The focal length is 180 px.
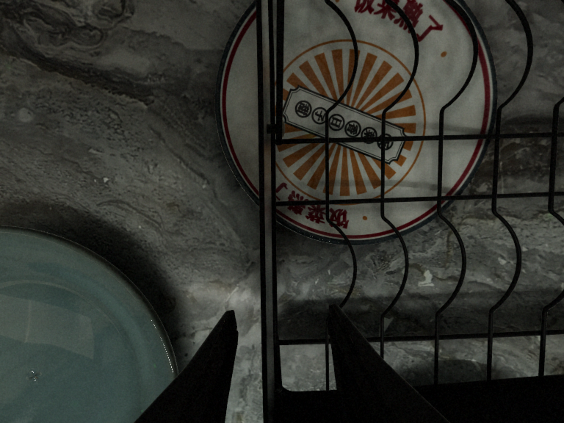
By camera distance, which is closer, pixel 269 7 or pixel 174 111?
pixel 269 7

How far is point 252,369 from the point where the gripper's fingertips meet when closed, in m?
0.090

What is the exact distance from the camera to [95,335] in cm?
13.2

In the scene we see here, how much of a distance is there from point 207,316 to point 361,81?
205 mm

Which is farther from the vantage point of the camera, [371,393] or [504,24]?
[504,24]

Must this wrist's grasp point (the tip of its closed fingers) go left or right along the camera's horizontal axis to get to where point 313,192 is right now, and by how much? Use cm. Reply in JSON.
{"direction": "right", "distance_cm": 2.2}

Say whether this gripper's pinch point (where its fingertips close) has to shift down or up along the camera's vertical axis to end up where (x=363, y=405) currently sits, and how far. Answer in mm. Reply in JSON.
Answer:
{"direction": "down", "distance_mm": 20}

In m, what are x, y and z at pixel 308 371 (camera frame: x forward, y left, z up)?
(0.145, -0.021, -0.127)

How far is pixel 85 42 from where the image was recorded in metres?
0.128

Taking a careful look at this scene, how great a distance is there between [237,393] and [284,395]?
0.057 m

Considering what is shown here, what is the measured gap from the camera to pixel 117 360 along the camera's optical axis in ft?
0.437

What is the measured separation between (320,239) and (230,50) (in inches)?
5.12

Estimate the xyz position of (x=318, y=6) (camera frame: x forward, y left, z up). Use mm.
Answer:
(119, -24, 133)

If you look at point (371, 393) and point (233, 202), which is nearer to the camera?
point (371, 393)

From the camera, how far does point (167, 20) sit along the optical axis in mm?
128

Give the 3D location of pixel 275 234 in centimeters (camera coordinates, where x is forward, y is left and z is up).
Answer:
(10.9, 0.4, -1.4)

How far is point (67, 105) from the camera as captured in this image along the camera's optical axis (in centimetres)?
13.1

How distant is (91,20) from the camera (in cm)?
12.7

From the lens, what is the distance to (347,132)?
0.421ft

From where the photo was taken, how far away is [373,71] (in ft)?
0.414

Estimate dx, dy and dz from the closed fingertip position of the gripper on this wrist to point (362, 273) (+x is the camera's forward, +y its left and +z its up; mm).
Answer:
(48, -62, 6)

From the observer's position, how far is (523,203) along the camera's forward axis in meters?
0.140

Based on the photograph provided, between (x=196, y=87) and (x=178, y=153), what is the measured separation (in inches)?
1.92

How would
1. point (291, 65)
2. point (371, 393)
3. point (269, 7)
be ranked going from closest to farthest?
point (371, 393) < point (269, 7) < point (291, 65)

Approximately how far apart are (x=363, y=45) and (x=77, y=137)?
0.696 feet

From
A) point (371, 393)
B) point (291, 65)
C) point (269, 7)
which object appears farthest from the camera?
point (291, 65)

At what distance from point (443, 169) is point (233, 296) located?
0.175 m
